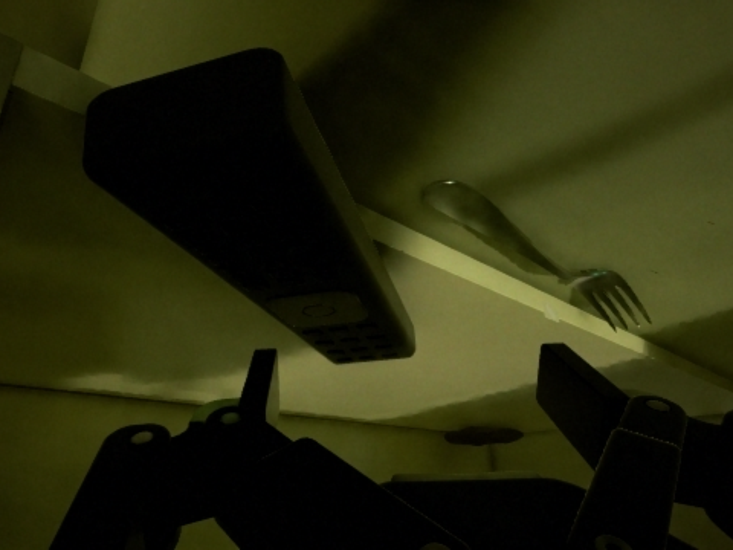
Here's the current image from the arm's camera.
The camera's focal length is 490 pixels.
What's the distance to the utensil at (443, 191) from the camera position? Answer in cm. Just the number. 17.9
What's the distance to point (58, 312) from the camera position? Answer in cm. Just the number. 24.3
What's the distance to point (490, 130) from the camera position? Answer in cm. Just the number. 15.4
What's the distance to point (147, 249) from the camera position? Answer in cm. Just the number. 18.4
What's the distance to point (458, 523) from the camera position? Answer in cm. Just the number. 8.5
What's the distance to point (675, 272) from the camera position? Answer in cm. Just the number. 26.7
